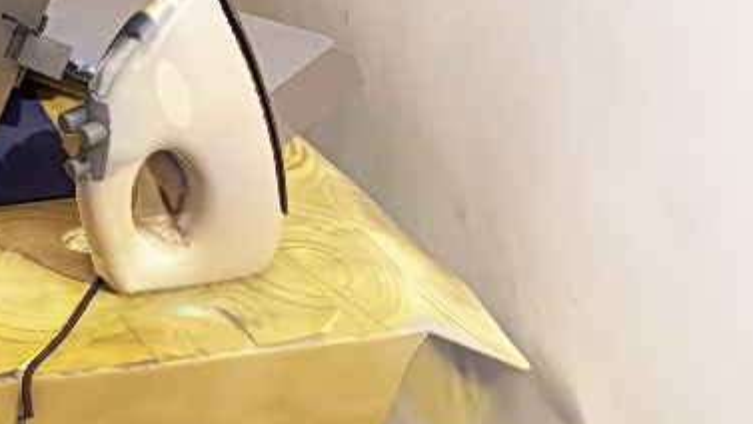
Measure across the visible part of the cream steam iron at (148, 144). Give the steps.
True size ~ 14.8 cm
Edge pixels: (66, 169), (271, 108)
Size in pixels = sqrt((271 - 66)**2 + (169 - 108)**2) = 214 px
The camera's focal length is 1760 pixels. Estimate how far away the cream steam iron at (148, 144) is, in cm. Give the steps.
Distance = focal length * true size / size in pixels = 1760 * 14.8 / 214 = 121.7 cm
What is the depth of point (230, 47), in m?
1.19
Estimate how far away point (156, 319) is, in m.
1.24
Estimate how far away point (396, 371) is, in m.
1.30
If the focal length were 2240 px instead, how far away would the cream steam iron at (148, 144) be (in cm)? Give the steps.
Distance = focal length * true size / size in pixels = 2240 * 14.8 / 214 = 154.9 cm
